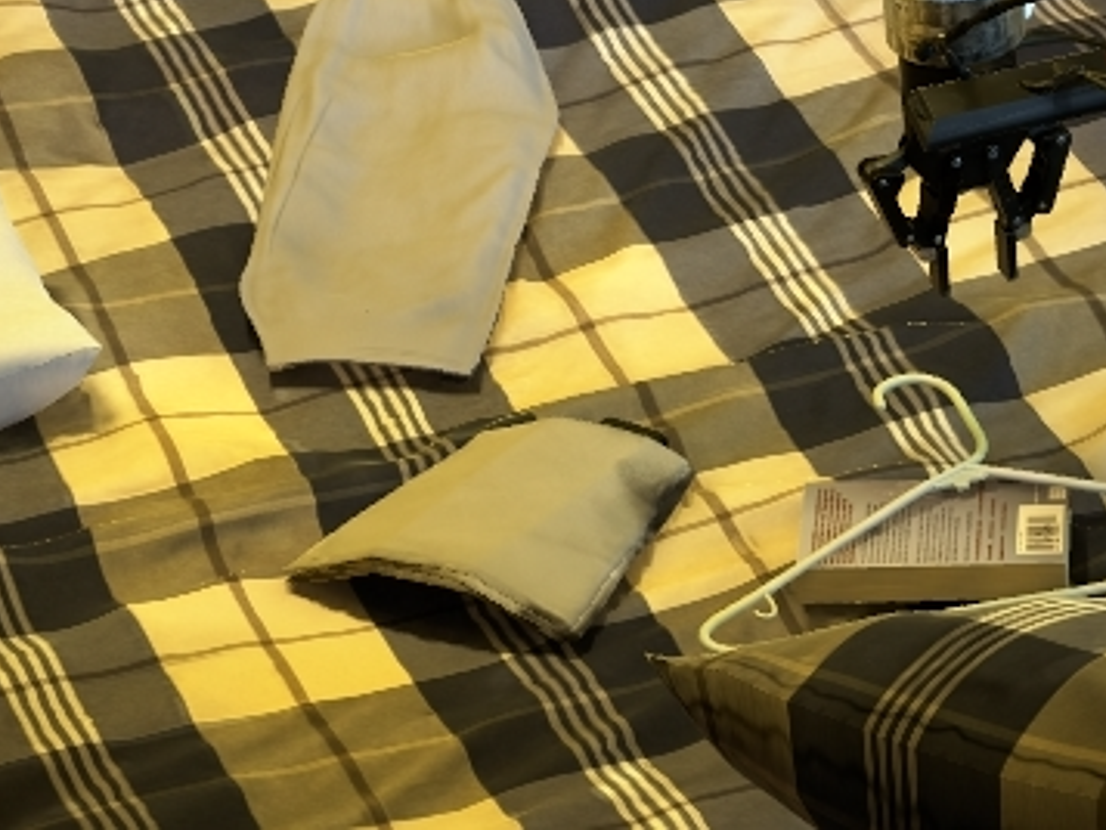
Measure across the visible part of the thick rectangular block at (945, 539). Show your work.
Real size ≈ 13.9 cm
Endpoints: (849, 542), (1068, 537)
Apparent size = √((1068 − 849)² + (542 − 537)²) = 219 px
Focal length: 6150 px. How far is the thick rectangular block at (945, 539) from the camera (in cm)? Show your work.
Depth = focal length × real size ÷ apparent size = 6150 × 13.9 ÷ 219 = 390.3 cm
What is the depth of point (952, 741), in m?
3.340
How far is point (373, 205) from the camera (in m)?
4.385
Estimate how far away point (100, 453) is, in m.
4.135
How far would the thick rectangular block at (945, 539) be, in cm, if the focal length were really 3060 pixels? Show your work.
Depth = focal length × real size ÷ apparent size = 3060 × 13.9 ÷ 219 = 194.2 cm
